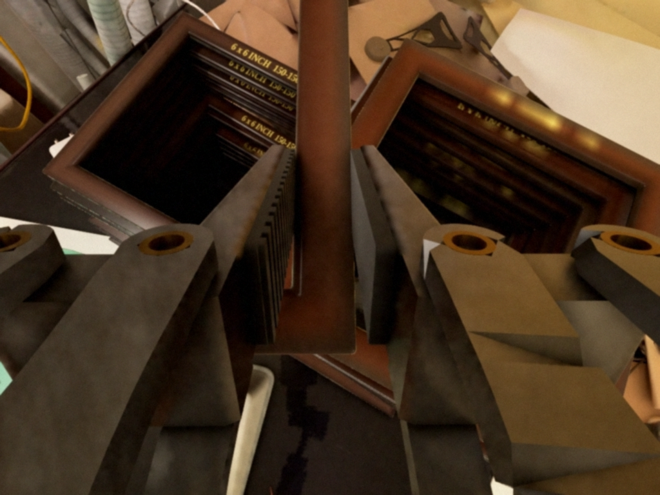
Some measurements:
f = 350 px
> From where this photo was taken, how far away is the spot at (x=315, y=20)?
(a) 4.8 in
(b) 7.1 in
a
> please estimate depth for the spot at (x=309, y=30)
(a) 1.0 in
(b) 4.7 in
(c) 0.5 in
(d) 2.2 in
b
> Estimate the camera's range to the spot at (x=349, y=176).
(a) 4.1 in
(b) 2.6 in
a
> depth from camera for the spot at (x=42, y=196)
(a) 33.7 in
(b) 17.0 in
b
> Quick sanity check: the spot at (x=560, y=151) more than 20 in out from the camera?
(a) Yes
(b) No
b
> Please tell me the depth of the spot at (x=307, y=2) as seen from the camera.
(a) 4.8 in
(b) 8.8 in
a
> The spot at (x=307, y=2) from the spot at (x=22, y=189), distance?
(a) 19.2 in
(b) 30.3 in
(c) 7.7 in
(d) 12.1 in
a
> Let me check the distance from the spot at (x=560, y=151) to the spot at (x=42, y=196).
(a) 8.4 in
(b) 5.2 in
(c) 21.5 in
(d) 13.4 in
c
